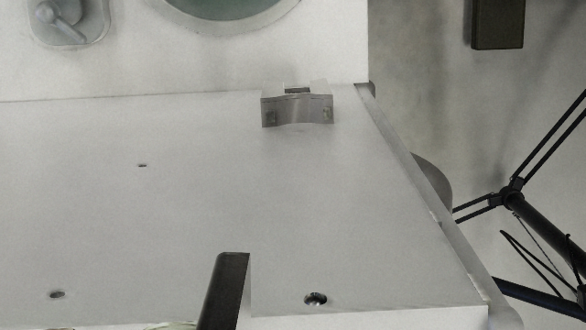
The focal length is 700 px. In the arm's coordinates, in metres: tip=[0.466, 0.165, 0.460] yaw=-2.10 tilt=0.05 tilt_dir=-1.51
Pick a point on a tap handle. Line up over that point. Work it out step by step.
Tap handle: pixel (65, 10)
Going straight down, the gripper lands at: (322, 51)
Gap right in the picture ≈ -0.189 m
Gap up in the picture ≈ 0.033 m
Picture right, in the arm's axes = (cos(yaw), sin(yaw)) = (cos(-2.10), sin(-2.10)) = (-0.505, -0.863)
Picture up, in the arm's axes = (-sin(yaw), cos(yaw)) = (0.863, -0.505)
Move = gap right × picture right + gap up × picture up = -0.189 × (-0.505, -0.863) + 0.033 × (0.863, -0.505) = (0.124, 0.146) m
New position = tip + move = (0.466, 0.165) + (0.124, 0.146) = (0.590, 0.311) m
Length of the move = √(0.124² + 0.146²) = 0.192 m
Lined up to begin with (within 0.02 m)? 0.192 ≥ 0.02, so no
